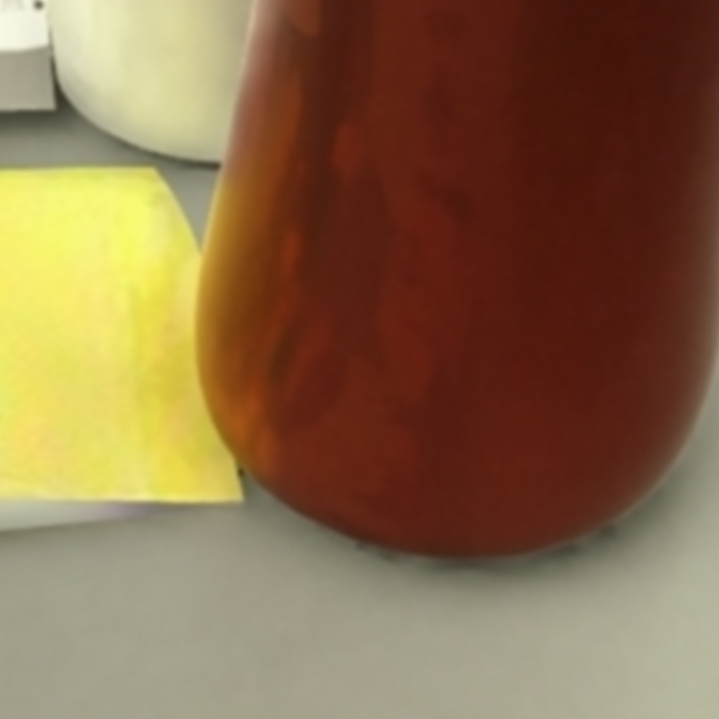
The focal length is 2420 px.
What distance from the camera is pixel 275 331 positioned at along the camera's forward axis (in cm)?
31.4

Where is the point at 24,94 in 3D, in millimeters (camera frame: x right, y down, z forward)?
(-55, -43, 394)

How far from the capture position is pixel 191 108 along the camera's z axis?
38.1cm

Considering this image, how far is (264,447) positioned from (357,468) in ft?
0.051

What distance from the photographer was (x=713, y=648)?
0.323 meters

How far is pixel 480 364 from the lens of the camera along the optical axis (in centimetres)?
30.3

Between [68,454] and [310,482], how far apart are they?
0.036 meters

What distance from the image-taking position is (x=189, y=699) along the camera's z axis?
1.019 ft

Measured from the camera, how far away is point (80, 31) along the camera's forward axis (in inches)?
15.06

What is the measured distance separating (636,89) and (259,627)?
0.294ft

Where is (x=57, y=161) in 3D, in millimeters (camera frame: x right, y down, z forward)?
(-49, -32, 391)

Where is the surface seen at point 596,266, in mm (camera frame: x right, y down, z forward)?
(29, -11, 297)

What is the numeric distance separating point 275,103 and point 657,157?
48 mm

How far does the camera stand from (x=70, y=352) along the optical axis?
35.3cm

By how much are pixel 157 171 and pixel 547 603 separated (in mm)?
107

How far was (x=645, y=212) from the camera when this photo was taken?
0.295 meters

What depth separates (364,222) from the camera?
296 mm

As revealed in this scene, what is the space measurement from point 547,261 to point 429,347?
0.77 inches
